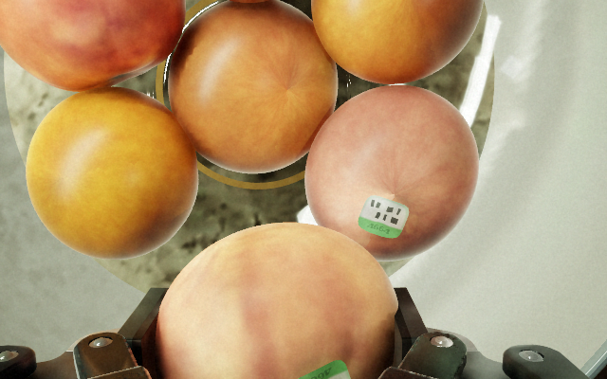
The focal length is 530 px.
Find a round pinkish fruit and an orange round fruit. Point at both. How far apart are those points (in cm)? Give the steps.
Round pinkish fruit: at (418, 191), depth: about 17.7 cm
Orange round fruit: at (222, 77), depth: about 18.3 cm
Offset across the image: about 7.7 cm
Depth offset = 18.3 - 17.7 = 0.6 cm
Total distance = sqrt(offset across the image^2 + depth offset^2) = sqrt(7.7^2 + 0.6^2) = 7.7 cm
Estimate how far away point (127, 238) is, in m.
0.186
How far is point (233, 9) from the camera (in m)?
0.189
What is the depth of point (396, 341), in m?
0.141
